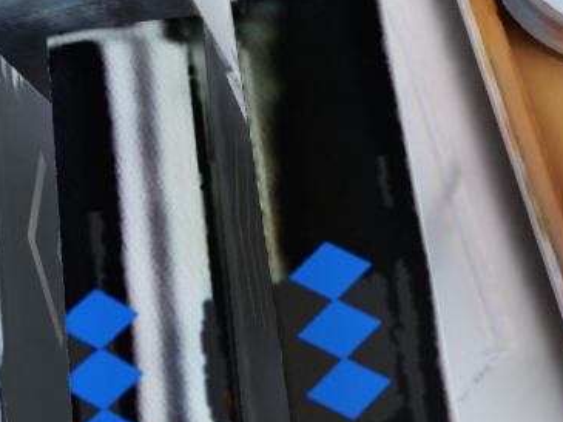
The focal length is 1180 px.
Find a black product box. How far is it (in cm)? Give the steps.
Location: (343, 108)
Opposite edges: (274, 312), (434, 287)
Size in the image = √((434 - 274)² + (312 - 287)²) = 162 px
True size ≈ 2.2 cm
Depth = focal length × true size / size in the image = 1180 × 2.2 / 162 = 16.0 cm
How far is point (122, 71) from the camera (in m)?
0.17
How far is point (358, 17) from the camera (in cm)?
17.1
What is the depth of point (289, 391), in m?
0.16
